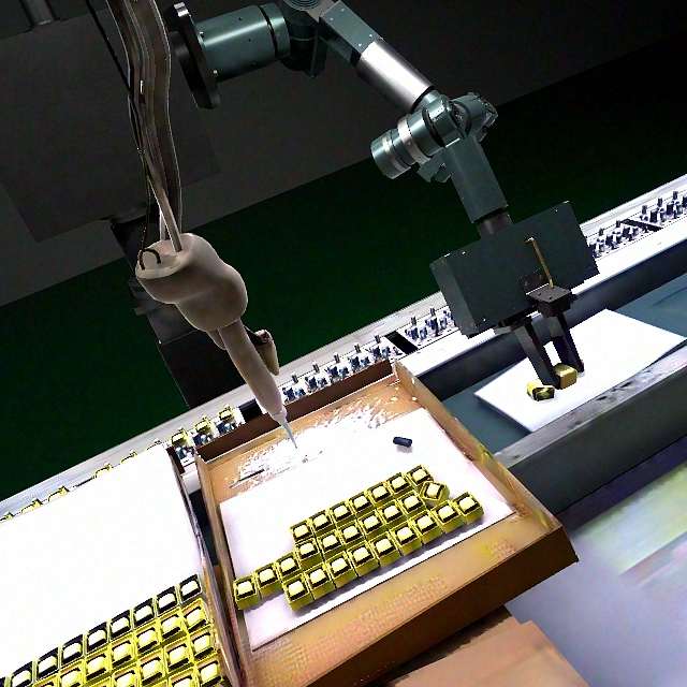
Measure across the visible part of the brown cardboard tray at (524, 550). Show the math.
Physical span ≈ 29.6 cm
Edge pixels: (225, 594), (496, 458)
Span in pixels = √((496 − 225)² + (594 − 458)²) = 303 px
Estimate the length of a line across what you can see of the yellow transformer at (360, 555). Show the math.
Physical span ≈ 2.7 cm
Edge pixels: (355, 545), (369, 570)
Span in pixels = √((369 − 355)² + (570 − 545)²) = 29 px
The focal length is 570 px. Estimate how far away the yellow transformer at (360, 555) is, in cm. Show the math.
Depth = focal length × physical span ÷ span in pixels = 570 × 2.7 ÷ 29 = 53.1 cm
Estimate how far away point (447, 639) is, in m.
0.459
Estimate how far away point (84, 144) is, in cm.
86.4
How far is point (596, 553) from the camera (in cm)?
61.8
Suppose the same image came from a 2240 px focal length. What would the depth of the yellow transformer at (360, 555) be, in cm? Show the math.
Depth = focal length × physical span ÷ span in pixels = 2240 × 2.7 ÷ 29 = 208.6 cm
